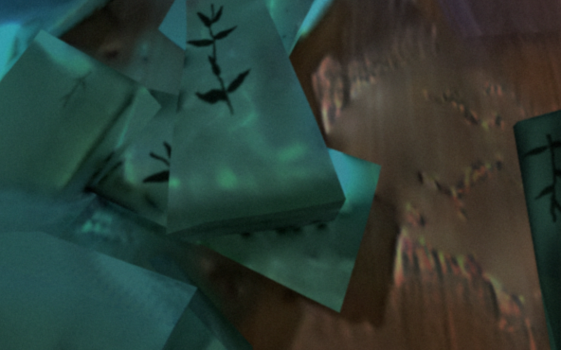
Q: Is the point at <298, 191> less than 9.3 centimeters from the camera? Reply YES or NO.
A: YES.
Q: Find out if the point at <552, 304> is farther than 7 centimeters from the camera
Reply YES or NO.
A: YES.
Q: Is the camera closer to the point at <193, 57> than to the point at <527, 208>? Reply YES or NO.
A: YES.
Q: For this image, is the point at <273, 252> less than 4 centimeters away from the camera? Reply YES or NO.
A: NO.
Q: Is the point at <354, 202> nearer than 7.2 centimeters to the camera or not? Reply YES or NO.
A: NO.
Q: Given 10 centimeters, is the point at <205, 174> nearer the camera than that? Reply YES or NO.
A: YES.
